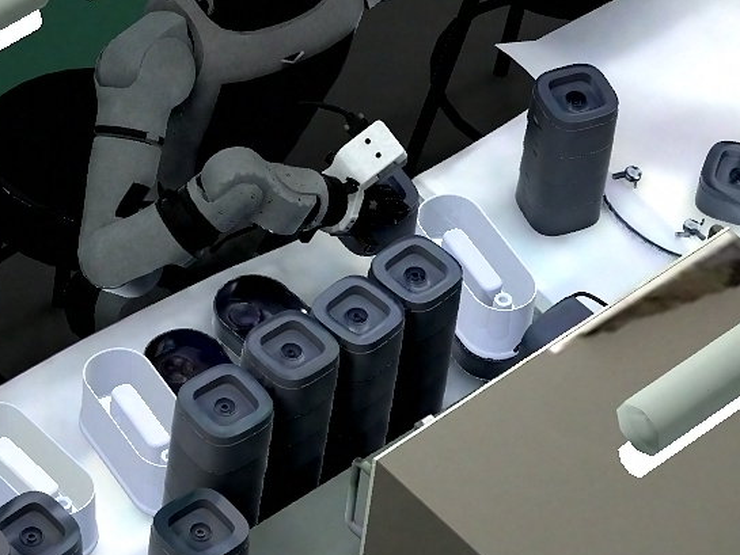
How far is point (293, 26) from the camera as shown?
4.07 meters

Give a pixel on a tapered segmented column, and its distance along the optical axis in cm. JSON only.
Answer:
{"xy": [340, 418], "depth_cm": 396.2}

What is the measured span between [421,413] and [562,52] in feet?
2.02

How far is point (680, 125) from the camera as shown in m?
4.46

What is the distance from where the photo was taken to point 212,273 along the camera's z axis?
4.37 m

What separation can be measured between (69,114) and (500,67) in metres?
0.89

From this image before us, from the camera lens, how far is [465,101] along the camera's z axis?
5500 mm

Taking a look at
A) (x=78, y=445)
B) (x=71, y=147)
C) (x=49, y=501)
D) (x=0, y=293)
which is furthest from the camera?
(x=0, y=293)

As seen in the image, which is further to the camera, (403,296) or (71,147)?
(71,147)

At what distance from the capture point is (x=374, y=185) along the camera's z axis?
13.305 ft

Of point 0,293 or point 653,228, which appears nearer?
point 653,228

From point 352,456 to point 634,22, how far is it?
0.78m

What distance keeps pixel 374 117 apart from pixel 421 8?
0.22 meters

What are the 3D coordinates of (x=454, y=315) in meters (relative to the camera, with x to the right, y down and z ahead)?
(0.081, 0.036, 3.985)

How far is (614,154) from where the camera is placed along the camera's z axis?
14.514 ft

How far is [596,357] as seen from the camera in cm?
386.5

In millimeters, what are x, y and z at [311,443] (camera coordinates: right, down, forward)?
(-55, 156, 3931)

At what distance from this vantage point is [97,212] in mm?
3996
